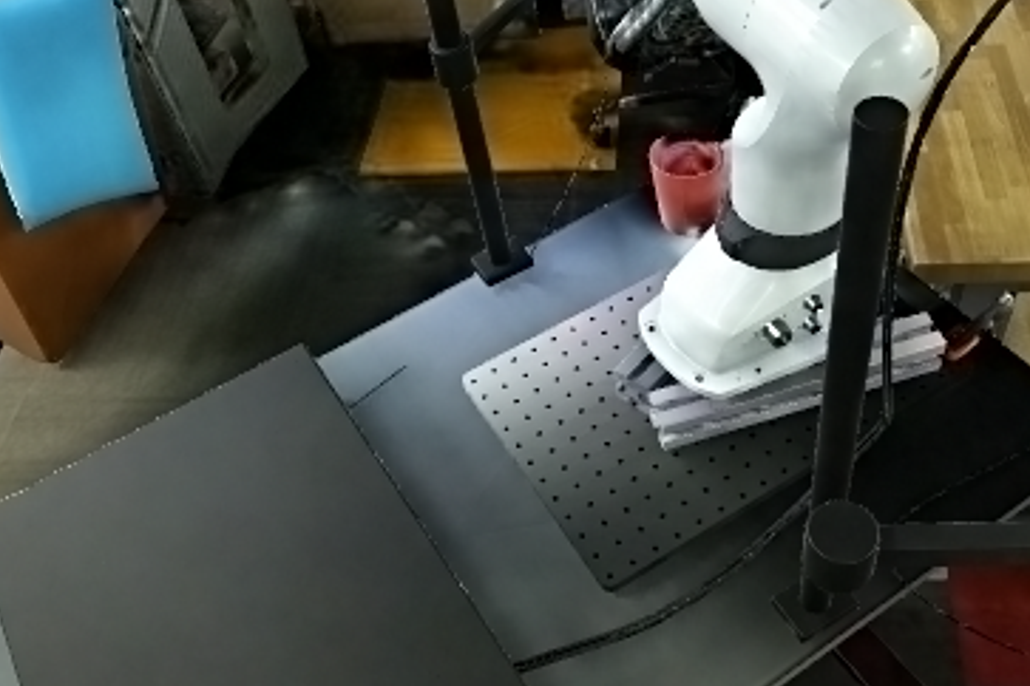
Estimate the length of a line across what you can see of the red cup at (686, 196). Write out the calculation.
Real span ~ 12.2 cm
Edge pixels: (686, 133), (686, 237)
Span in pixels = 237 - 133 = 104 px
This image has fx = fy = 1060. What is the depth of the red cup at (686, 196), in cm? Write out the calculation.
Distance from the camera = focal length * real span / span in pixels = 1060 * 12.2 / 104 = 124.3 cm
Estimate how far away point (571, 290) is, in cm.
124.0
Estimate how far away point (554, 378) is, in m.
1.143
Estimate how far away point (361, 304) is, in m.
2.320
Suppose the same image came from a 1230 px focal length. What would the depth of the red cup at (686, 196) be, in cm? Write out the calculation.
Distance from the camera = focal length * real span / span in pixels = 1230 * 12.2 / 104 = 144.3 cm
